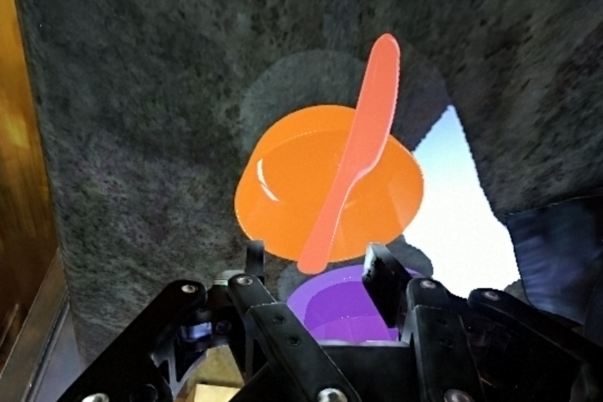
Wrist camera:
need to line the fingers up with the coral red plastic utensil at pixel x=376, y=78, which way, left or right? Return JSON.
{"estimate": "right"}
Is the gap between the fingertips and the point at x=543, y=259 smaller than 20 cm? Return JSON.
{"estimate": false}
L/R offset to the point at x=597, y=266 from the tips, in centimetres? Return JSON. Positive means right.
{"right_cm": 31.2}
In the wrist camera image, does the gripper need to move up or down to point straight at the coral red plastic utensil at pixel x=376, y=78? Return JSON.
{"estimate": "up"}
